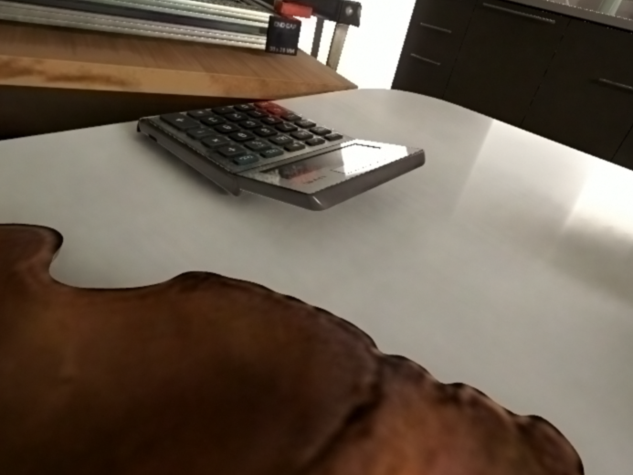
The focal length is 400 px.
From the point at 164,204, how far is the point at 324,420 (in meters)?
0.152

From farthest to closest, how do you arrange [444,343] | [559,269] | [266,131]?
1. [266,131]
2. [559,269]
3. [444,343]

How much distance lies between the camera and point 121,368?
86mm

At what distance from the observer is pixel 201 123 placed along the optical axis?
242 mm

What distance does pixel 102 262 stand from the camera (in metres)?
0.158

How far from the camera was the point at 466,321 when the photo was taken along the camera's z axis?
0.545 feet

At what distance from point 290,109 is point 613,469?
0.994ft

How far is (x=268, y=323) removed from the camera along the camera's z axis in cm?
8.8

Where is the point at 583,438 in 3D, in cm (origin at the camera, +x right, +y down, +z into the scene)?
(8.6, 6.5, 13.2)

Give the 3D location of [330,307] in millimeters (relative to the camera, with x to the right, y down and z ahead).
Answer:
(6, 27, 159)

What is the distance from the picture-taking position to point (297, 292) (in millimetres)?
163

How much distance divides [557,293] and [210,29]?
0.389 meters

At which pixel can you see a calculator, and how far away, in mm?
(256,161), 210 mm

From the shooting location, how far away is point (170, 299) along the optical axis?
91mm

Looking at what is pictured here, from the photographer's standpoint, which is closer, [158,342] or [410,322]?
[158,342]

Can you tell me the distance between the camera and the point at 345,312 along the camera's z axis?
0.520ft

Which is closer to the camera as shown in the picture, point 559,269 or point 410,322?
point 410,322

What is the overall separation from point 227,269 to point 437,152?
0.220 metres
